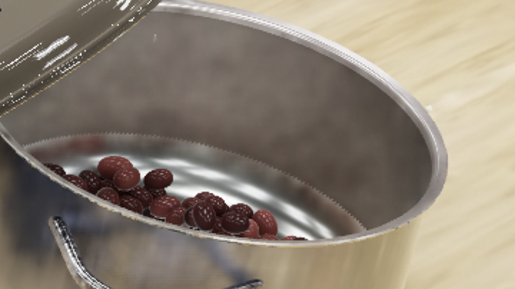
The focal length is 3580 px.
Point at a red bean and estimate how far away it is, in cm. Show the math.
Pixel: (225, 225)
Endpoints: (190, 207), (250, 224)
Size in the image = √((250 − 190)² + (224 − 207)²) = 62 px
Physical size ≈ 1.7 cm
Distance = focal length × physical size ÷ size in the image = 3580 × 1.7 ÷ 62 = 98.2 cm
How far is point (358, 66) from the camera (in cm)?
93.3
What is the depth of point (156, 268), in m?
0.849
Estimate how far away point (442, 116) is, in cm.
102.5
